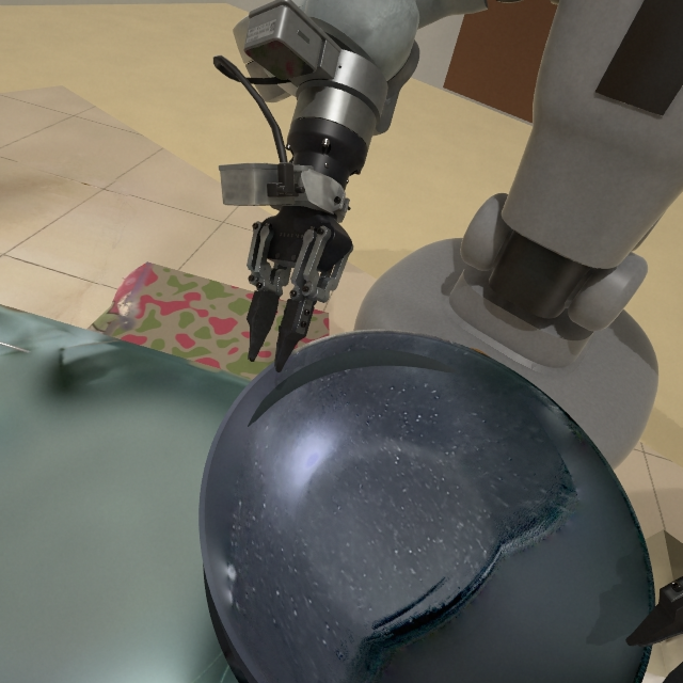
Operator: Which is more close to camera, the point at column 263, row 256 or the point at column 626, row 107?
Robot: the point at column 263, row 256
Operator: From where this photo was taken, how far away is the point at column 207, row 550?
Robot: about 28.5 centimetres
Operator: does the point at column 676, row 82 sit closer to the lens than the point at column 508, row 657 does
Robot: nope
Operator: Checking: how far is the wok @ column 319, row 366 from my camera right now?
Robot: about 42.6 centimetres
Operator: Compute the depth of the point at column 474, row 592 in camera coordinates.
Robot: about 36.3 centimetres
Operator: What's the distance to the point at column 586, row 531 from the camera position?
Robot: about 36.3 centimetres
